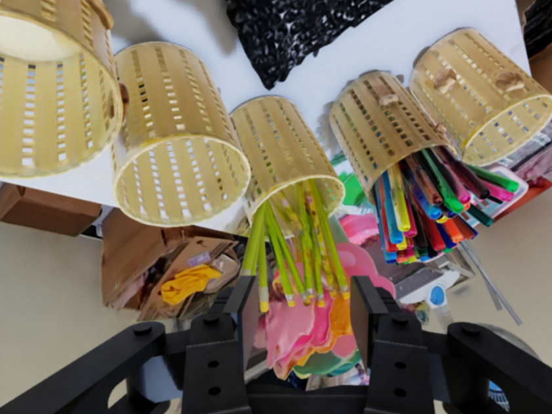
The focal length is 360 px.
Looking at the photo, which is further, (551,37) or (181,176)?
(551,37)

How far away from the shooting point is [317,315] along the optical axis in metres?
0.34

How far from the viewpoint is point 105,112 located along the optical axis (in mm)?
194

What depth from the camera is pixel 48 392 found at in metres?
0.08

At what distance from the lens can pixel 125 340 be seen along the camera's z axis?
0.10m

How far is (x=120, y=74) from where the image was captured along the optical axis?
9.35 inches

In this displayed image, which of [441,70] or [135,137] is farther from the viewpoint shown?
[441,70]

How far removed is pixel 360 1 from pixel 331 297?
0.783 ft

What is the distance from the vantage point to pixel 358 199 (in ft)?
1.55

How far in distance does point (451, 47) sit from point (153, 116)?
27.1 centimetres

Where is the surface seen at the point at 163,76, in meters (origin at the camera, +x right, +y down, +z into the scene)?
(-0.069, -0.081, 0.227)

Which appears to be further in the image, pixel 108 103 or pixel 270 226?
pixel 270 226

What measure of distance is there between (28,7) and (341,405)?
6.50 inches

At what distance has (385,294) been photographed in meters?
0.14

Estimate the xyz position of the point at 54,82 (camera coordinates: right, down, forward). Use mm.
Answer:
(-134, -75, 225)

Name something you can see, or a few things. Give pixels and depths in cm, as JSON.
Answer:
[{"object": "yellow-green stick", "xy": [247, 253], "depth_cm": 26.4}, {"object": "light tan basket", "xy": [72, 22], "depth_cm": 14.9}]

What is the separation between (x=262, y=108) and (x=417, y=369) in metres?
0.27

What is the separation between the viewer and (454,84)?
0.31 m
